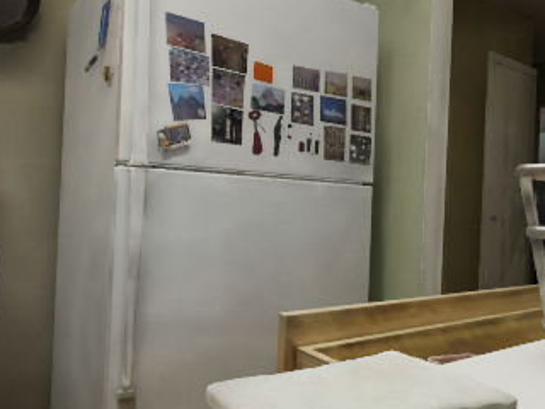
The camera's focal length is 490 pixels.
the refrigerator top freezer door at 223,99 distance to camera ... 1.24 m
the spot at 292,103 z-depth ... 1.34 m
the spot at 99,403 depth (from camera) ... 1.19 m
